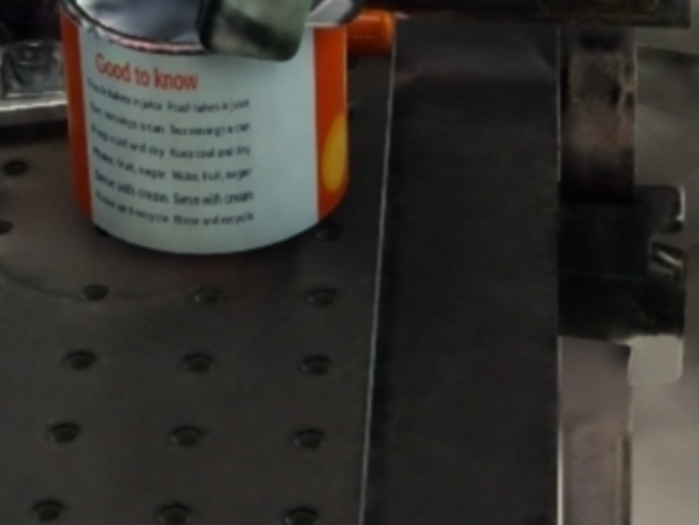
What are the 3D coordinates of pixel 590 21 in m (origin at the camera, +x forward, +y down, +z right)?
(0.713, -0.060, 0.059)

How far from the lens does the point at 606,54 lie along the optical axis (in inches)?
28.50

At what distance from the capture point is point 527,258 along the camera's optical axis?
664mm

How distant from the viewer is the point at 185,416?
597 mm

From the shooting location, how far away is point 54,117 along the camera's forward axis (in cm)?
68.5

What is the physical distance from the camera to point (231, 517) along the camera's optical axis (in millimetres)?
569

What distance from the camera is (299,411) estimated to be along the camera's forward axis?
0.597 m

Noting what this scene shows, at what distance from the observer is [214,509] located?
22.50 inches

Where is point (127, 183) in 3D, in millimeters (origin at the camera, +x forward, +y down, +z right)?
(638, -18, -49)

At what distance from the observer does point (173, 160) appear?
629mm

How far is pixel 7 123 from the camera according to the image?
2.242 ft
